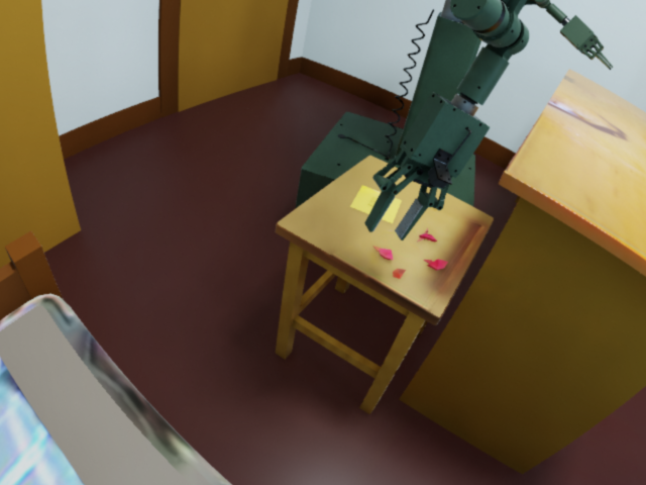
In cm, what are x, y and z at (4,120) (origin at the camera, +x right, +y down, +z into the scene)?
(-91.8, -36.3, 92.4)

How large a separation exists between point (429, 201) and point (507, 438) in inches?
28.06

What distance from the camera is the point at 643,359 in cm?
60.0

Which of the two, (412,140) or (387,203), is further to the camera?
(387,203)

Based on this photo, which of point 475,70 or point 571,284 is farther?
point 571,284

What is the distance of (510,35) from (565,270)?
1.347 feet

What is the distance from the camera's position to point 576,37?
46.79 inches

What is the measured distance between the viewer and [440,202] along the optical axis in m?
0.621

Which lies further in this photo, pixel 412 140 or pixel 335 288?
pixel 335 288

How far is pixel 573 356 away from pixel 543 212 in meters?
0.315

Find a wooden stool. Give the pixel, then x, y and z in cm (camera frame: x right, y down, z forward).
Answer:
(465, 228), at (33.1, -3.4, 92.9)

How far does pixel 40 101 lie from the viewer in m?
1.000

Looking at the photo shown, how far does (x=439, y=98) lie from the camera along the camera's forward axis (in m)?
0.519

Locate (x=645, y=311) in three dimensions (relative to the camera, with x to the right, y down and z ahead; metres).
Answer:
(0.562, 0.113, 0.566)

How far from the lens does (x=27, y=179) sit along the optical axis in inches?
42.78

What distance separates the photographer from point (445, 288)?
77.1cm

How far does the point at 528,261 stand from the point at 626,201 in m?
0.229

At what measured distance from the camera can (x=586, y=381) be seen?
0.702 metres
